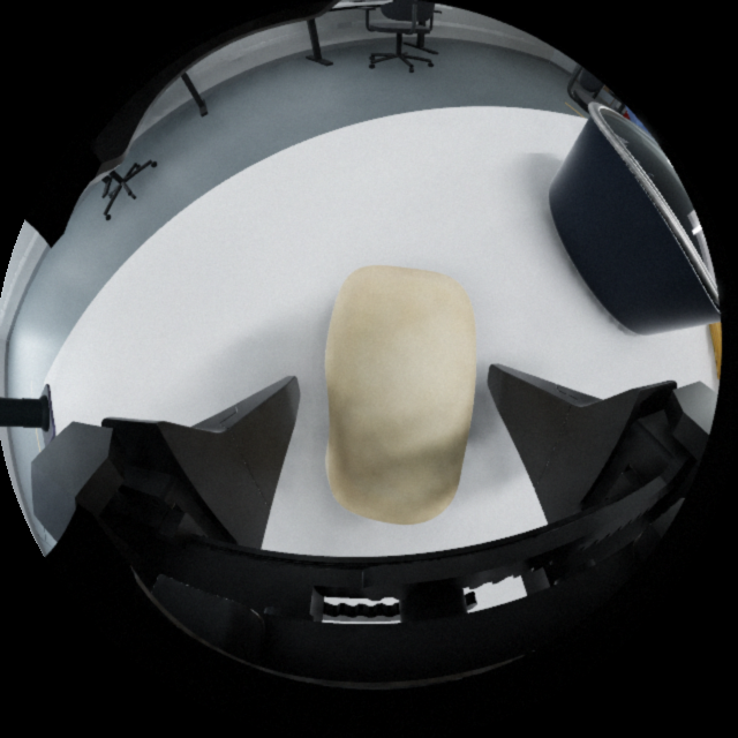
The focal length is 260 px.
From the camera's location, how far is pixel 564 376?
0.126 m

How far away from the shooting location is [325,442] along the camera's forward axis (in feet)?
0.421

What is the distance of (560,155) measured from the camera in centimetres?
14.8

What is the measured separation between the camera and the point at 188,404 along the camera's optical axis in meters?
0.133

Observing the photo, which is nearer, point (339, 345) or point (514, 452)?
point (339, 345)

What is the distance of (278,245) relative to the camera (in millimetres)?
142

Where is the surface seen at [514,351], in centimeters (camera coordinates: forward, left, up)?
(12.9, -8.2, 1.0)

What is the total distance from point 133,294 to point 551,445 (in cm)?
28.2

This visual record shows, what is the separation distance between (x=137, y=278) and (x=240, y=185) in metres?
0.117

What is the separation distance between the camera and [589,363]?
126 mm

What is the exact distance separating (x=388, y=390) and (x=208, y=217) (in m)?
0.191

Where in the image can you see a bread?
(400,326)

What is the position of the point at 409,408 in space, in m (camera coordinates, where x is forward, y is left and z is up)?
(0.088, -0.014, -0.014)

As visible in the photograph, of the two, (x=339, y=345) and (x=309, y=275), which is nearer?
(x=339, y=345)

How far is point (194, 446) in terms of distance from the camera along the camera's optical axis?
4.7 centimetres

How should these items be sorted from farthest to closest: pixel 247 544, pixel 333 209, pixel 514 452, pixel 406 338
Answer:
1. pixel 333 209
2. pixel 514 452
3. pixel 406 338
4. pixel 247 544

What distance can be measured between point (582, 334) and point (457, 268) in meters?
0.097

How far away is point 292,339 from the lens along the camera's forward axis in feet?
0.442
